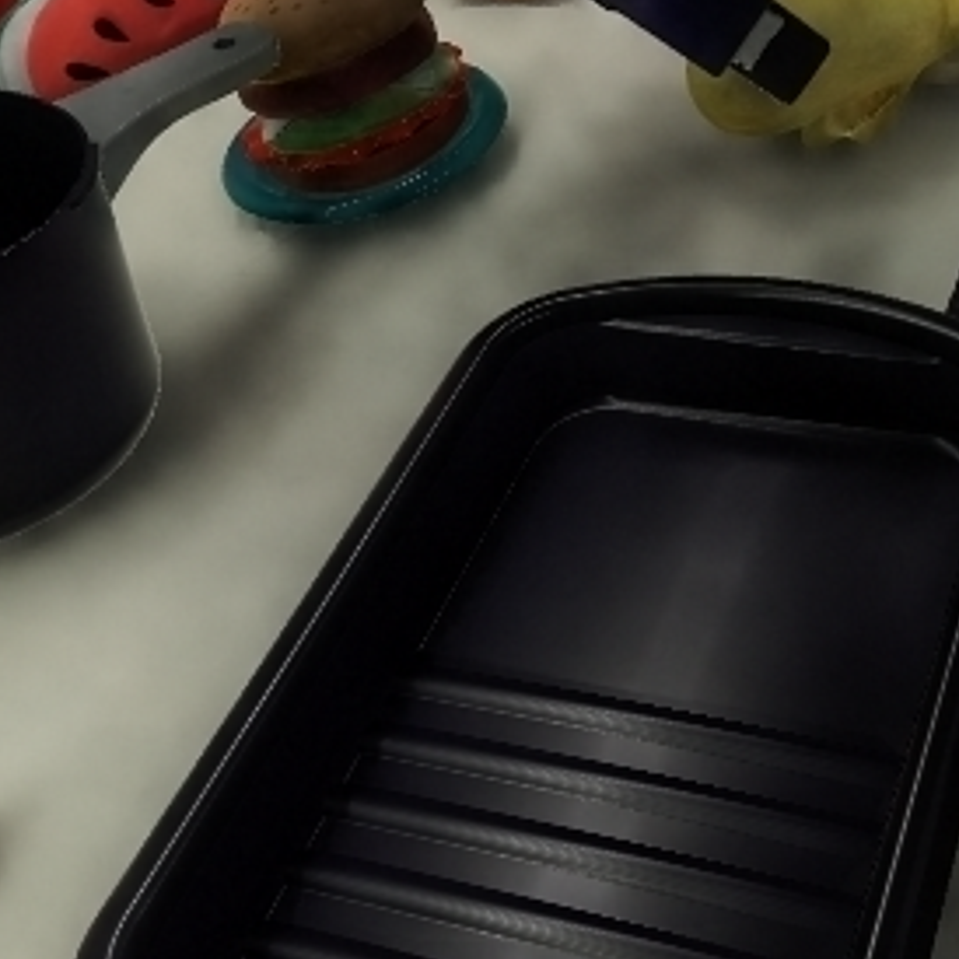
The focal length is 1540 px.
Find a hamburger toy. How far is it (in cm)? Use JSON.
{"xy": [355, 64], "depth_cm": 48.2}
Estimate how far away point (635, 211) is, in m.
0.492
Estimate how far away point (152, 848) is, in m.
0.300
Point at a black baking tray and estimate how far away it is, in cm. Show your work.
Location: (621, 810)
Edges: (242, 694), (951, 867)
Size in the image = √((951 − 242)² + (867 − 694)²) = 730 px
Actual size ≈ 15.0 cm
Distance from the camera = focal length × actual size ÷ size in the image = 1540 × 15.0 ÷ 730 = 31.6 cm
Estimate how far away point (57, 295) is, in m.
0.384
